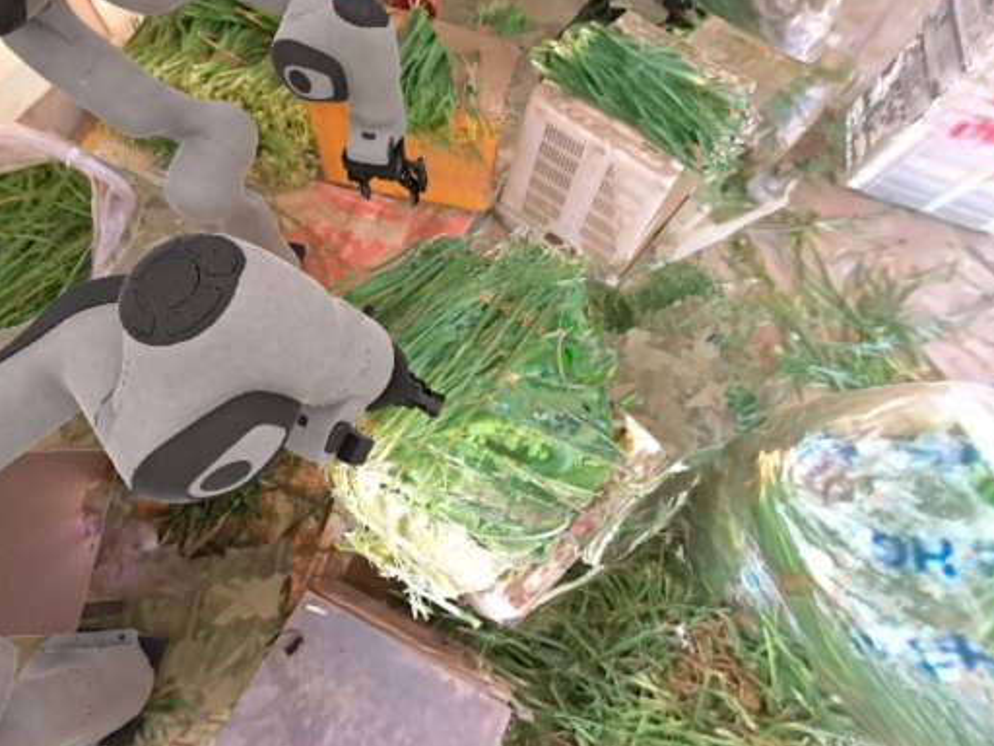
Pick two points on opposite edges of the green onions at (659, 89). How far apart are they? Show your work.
True size ≈ 49.0 cm
Endpoints: (567, 27), (745, 148)
Size in the image = √((745 − 567)² + (148 − 27)²) = 215 px
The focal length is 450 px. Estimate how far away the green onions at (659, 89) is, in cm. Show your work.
Distance = focal length × true size ÷ size in the image = 450 × 49.0 ÷ 215 = 102.6 cm
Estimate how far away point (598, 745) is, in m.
0.747
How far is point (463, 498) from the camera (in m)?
0.561
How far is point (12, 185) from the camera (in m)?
0.841
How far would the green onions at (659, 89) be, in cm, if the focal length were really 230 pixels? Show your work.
Distance = focal length × true size ÷ size in the image = 230 × 49.0 ÷ 215 = 52.4 cm
